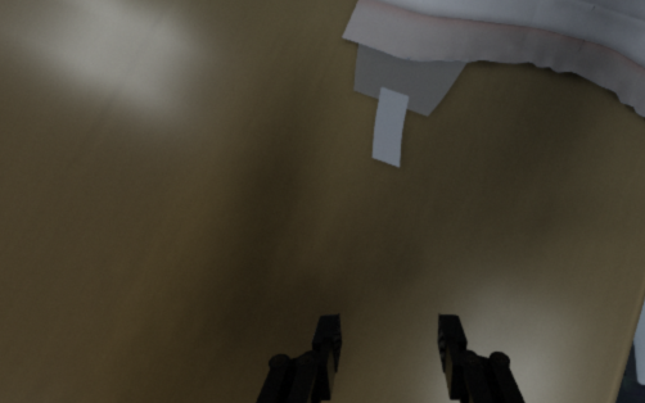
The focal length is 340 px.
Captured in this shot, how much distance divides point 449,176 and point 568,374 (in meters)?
0.151

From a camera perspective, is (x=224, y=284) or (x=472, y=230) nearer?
(x=472, y=230)

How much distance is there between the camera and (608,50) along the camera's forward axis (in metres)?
0.208

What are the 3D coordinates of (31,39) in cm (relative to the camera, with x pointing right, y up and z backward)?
(-21.9, 12.6, -32.1)

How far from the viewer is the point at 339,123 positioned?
0.253 metres

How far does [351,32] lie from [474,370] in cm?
24.3

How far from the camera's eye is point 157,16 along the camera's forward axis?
0.993 feet

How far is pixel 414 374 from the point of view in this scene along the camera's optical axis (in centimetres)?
20.8

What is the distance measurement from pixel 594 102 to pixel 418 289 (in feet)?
0.613

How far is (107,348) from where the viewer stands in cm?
25.7

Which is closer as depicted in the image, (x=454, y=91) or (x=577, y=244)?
(x=577, y=244)

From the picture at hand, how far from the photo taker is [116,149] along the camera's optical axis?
0.286 metres

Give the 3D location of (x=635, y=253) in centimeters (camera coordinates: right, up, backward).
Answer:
(21.2, -3.5, -18.9)

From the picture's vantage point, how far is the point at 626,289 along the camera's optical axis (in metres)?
0.186

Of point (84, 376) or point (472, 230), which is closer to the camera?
point (472, 230)

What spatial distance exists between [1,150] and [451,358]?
350 mm

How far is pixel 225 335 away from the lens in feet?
0.791
